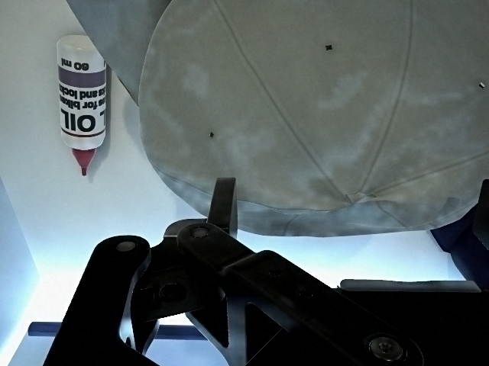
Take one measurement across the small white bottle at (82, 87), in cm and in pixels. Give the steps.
Physical size ~ 13.3 cm
Endpoints: (80, 35), (87, 169)
Size in the image = sqrt((87 - 80)**2 + (169 - 35)**2) = 134 px
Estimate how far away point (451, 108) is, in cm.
16.0
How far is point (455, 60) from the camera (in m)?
0.16
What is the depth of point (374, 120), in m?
0.16
